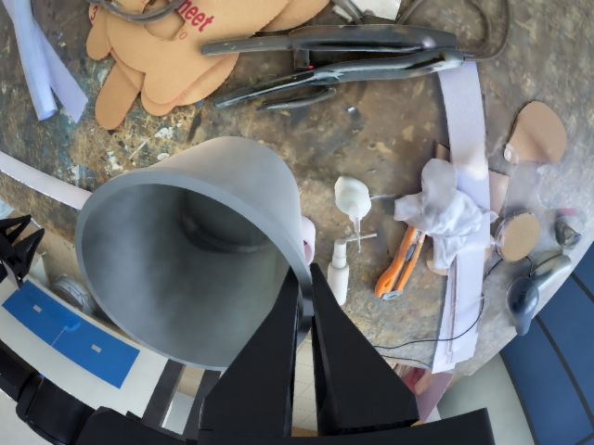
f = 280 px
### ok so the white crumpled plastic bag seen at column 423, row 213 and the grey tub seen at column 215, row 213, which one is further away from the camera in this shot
the white crumpled plastic bag

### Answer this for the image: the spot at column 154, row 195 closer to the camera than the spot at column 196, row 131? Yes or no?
yes

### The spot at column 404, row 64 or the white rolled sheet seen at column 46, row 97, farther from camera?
the white rolled sheet seen at column 46, row 97

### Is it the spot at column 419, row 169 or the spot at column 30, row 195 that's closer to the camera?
the spot at column 419, row 169

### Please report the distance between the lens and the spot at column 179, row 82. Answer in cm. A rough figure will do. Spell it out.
thirty-two centimetres

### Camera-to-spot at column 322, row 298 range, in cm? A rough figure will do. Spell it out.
nine centimetres

